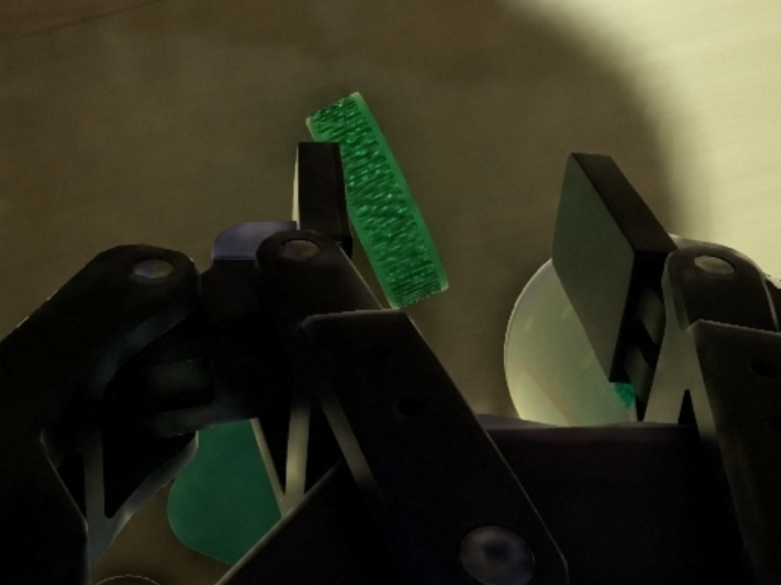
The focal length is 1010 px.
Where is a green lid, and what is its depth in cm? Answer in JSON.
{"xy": [391, 221], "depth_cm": 25.5}
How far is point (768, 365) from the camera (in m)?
0.103
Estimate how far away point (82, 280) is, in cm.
11.9
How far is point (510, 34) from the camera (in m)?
0.310
